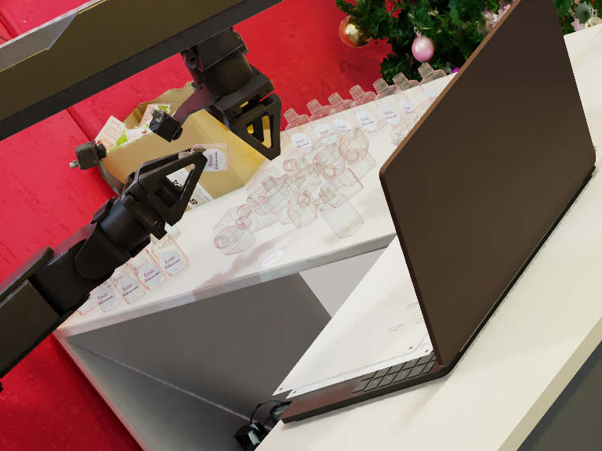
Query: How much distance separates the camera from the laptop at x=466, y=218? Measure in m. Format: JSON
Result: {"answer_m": 3.10}
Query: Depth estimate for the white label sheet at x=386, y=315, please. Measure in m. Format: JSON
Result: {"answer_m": 3.30}
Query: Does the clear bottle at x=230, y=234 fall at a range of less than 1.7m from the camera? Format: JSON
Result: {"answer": false}
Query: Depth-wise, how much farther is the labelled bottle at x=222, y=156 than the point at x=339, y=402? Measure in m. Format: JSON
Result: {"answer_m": 0.53}
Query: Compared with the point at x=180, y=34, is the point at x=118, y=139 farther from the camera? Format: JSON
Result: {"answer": true}
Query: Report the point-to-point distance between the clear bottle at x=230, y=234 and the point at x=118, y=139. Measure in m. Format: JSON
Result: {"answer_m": 0.39}
